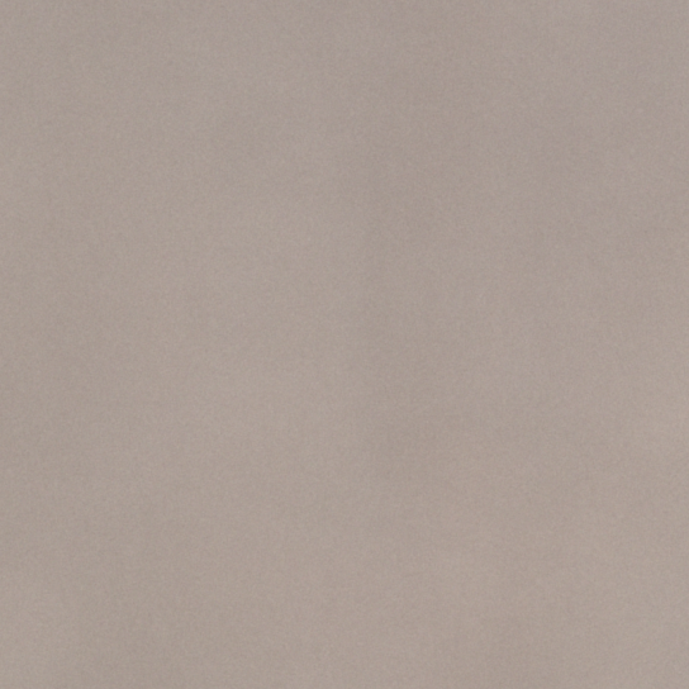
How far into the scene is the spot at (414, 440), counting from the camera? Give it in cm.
I'd estimate 37 centimetres.
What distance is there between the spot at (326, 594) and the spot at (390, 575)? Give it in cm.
approx 2 centimetres
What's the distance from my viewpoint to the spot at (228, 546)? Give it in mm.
Maybe 386 millimetres.
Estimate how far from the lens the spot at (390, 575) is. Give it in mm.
Maybe 384 millimetres.
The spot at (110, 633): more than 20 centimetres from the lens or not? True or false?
true
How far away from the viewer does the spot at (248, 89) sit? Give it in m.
Somewhere near 0.34 metres.
